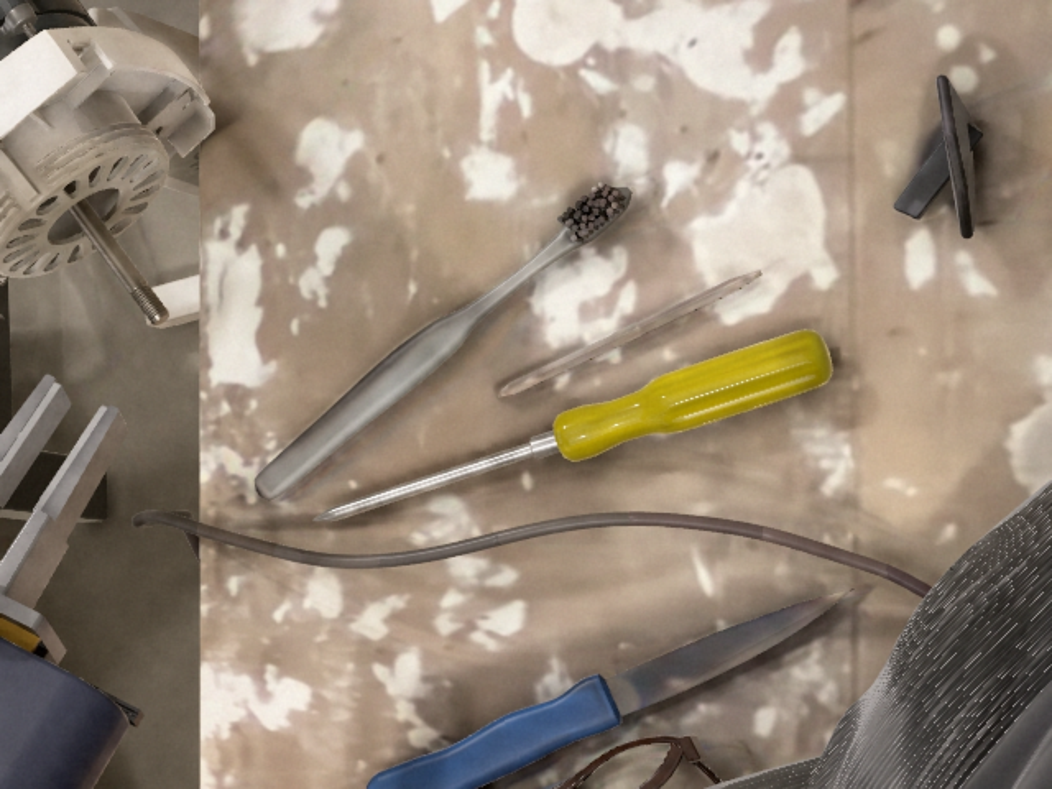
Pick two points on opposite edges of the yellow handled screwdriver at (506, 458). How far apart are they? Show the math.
Actual size ≈ 21.9 cm
Edges: (321, 520), (829, 351)
Size in pixels = √((829 - 321)² + (520 - 351)²) = 535 px
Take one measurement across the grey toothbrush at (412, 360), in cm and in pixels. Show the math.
Actual size ≈ 19.9 cm
Edges: (256, 489), (625, 187)
Size in pixels = √((625 - 256)² + (489 - 187)²) = 477 px
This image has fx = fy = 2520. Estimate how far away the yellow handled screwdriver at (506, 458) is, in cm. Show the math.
Depth = focal length × actual size / size in pixels = 2520 × 21.9 / 535 = 103.2 cm
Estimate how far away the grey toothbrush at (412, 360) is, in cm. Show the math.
Depth = focal length × actual size / size in pixels = 2520 × 19.9 / 477 = 105.1 cm
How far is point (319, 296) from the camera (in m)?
1.052
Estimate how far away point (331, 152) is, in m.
1.053
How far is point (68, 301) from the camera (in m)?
1.976
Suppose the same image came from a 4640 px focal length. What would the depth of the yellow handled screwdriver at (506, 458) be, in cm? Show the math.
Depth = focal length × actual size / size in pixels = 4640 × 21.9 / 535 = 189.9 cm
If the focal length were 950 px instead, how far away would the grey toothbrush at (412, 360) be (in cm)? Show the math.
Depth = focal length × actual size / size in pixels = 950 × 19.9 / 477 = 39.6 cm
